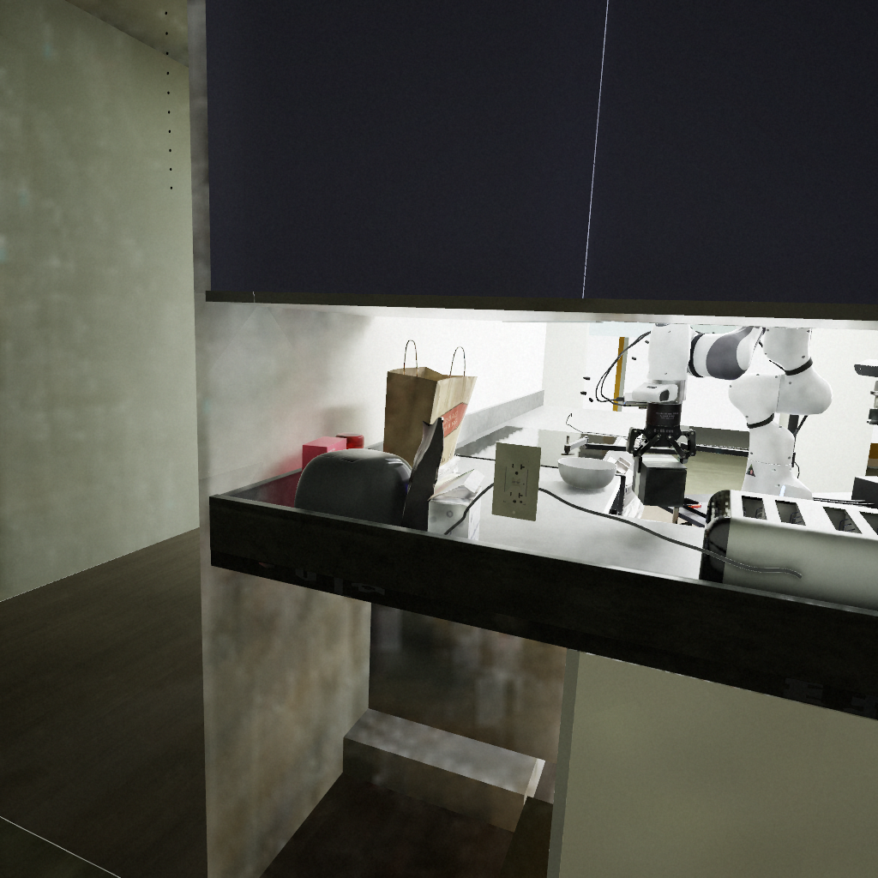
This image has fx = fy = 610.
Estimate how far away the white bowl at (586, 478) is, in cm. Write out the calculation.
Actual size ≈ 15.5 cm
Opposite edges: (559, 471), (614, 475)
Apparent size = √((614 − 559)² + (475 − 471)²) = 55 px
Distance from the camera = focal length × actual size / apparent size = 610 × 15.5 / 55 = 171.9 cm
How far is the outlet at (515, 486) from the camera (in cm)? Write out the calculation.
Actual size ≈ 11.2 cm
Opposite edges: (513, 517), (518, 445)
Apparent size = √((518 − 513)² + (517 − 445)²) = 72 px
Distance from the camera = focal length × actual size / apparent size = 610 × 11.2 / 72 = 94.9 cm
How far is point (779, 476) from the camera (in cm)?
169.3
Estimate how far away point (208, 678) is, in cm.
119.4
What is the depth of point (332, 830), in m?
1.580
